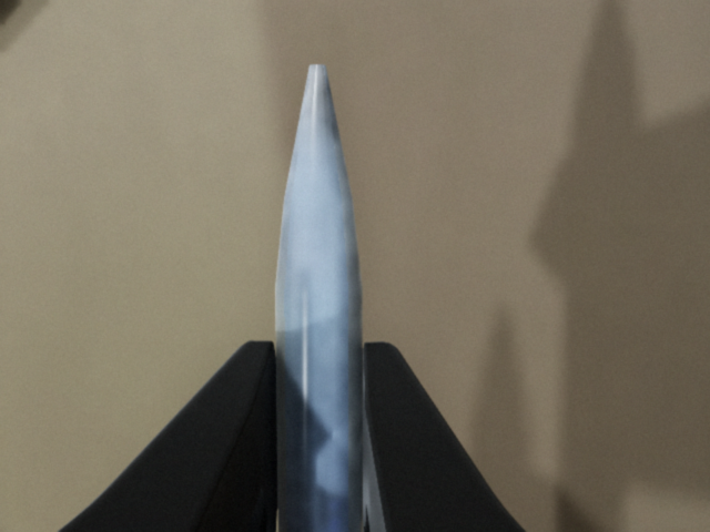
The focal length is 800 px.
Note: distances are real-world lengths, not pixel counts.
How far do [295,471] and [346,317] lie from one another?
0.64 inches

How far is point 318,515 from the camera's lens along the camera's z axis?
0.259 ft

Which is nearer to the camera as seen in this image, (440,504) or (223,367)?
(440,504)

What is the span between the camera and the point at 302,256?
7.6 cm

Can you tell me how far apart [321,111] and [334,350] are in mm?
23

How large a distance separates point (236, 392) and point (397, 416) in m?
0.014

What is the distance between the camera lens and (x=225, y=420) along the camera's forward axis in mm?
61

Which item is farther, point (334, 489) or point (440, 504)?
point (334, 489)

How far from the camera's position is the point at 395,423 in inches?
2.37

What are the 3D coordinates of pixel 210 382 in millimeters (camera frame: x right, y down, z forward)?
(-12, 10, 68)

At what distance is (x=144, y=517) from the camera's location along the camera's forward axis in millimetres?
47

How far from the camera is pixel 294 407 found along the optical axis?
7.8 centimetres

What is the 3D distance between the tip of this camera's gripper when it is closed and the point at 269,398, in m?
0.010

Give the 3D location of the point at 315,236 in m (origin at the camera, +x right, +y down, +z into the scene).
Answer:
(-0.004, -0.003, 0.076)

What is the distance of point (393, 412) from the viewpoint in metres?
0.062

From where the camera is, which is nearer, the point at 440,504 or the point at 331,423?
the point at 440,504

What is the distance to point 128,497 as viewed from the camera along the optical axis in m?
0.049

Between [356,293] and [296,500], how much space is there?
22 mm

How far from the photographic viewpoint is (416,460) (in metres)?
0.054

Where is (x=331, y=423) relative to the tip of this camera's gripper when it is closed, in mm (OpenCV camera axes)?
(1, 3, -7)

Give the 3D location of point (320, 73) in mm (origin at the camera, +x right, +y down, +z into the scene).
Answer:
(-3, -19, 77)
